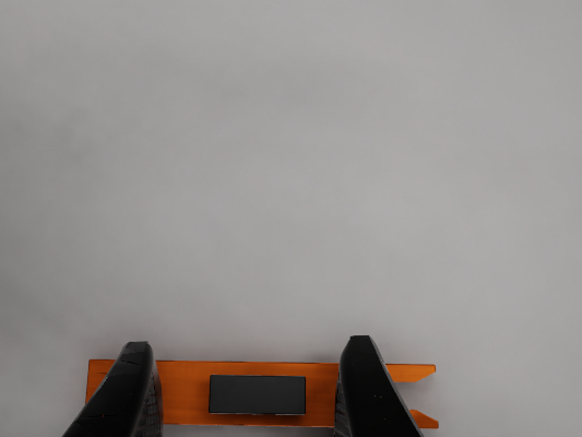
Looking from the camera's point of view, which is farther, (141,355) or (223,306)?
(223,306)

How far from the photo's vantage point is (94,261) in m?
0.141

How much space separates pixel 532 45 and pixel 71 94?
11.4 cm

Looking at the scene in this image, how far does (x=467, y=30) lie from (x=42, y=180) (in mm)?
110

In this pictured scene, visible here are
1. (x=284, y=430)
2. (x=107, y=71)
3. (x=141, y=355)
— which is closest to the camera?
(x=141, y=355)

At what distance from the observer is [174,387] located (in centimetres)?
13.1

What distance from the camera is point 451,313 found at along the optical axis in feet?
0.458

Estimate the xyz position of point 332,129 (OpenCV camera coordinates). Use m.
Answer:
(0.010, -0.021, 0.150)

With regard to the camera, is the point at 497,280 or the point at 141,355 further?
the point at 497,280

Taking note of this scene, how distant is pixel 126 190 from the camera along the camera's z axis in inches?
5.72

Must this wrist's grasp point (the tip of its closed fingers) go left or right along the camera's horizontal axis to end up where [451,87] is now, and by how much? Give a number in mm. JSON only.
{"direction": "right", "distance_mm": 47}

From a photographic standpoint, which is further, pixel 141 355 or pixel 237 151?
pixel 237 151

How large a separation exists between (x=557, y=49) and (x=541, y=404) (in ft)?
0.278

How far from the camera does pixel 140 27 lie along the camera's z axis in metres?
0.156

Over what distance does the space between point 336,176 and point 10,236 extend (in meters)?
0.076

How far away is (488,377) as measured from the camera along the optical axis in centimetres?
13.6

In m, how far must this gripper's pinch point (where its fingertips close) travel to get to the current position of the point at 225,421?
0.017

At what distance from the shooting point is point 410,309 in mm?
140

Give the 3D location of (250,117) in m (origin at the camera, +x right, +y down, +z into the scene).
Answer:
(-0.010, -0.024, 0.151)

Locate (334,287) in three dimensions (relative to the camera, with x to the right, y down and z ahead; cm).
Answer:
(1.0, 1.5, 14.0)

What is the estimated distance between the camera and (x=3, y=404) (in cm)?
13.3

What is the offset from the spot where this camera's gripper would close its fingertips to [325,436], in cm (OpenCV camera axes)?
(1.5, 1.6, 1.4)

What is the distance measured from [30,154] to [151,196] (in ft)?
0.102

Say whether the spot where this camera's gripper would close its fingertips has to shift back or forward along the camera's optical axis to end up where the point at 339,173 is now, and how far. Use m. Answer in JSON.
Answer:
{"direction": "forward", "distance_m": 0.029}

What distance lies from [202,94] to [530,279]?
0.087 meters

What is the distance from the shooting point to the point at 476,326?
0.139 m

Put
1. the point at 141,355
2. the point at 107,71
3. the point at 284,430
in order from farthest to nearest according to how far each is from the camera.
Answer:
1. the point at 107,71
2. the point at 284,430
3. the point at 141,355
